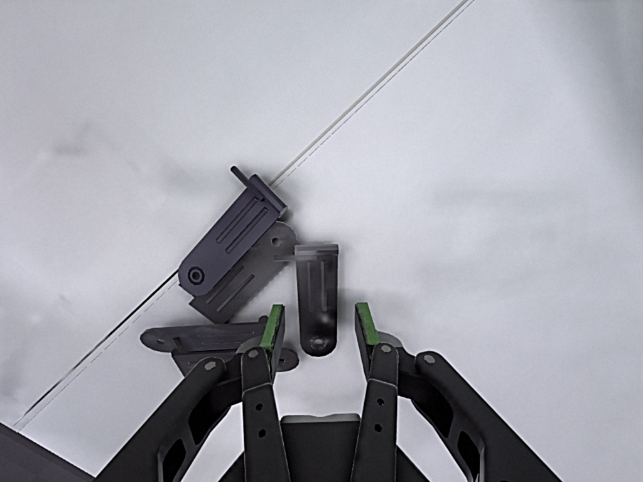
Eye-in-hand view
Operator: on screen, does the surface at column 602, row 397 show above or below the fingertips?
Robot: below
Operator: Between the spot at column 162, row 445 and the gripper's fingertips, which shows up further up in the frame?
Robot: the gripper's fingertips
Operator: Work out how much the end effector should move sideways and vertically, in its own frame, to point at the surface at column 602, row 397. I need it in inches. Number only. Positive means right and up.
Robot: [10.4, -4.1]
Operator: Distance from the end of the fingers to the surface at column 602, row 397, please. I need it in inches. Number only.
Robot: 11.2
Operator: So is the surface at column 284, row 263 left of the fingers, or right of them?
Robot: left
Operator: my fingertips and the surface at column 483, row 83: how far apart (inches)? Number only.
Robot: 7.2
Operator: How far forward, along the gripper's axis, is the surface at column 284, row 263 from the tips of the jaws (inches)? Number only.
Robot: 0.8
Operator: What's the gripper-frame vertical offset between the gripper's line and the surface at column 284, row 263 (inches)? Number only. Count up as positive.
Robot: 1.2
